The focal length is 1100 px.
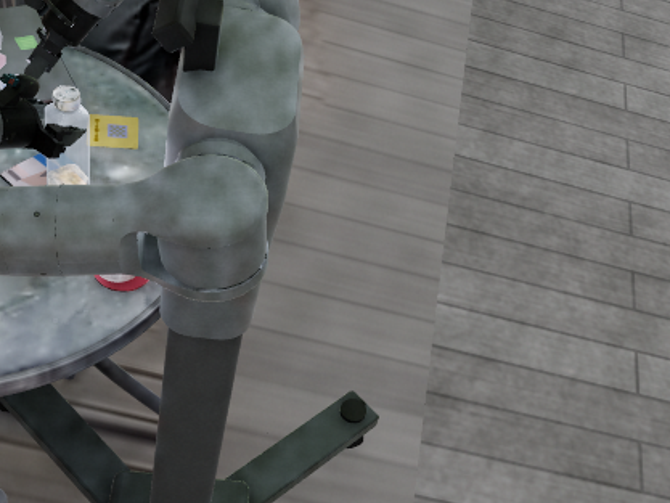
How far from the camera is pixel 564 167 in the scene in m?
3.211

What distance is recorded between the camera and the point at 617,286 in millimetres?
2935

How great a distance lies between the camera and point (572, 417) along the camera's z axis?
2.620 metres

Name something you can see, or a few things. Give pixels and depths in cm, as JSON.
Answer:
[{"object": "small yellow card", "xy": [114, 137], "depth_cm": 191.8}]

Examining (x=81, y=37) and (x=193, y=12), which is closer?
(x=193, y=12)

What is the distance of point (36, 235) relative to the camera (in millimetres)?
1094

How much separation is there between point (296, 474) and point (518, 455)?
0.576m

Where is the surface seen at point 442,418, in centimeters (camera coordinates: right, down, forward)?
(25.0, 38.9, 254.5)

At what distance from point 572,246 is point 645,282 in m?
0.222

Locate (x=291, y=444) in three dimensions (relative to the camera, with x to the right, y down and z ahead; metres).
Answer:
(-0.088, 0.396, 2.277)

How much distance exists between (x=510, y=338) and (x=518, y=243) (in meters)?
0.334

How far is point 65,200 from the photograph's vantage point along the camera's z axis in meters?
1.105

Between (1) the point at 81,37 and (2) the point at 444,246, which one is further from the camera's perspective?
(2) the point at 444,246

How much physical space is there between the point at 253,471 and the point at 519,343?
83.9 centimetres

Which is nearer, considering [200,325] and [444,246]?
[200,325]

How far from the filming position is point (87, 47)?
2.148 metres

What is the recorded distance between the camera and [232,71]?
121.8cm

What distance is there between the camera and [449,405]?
8.440 feet
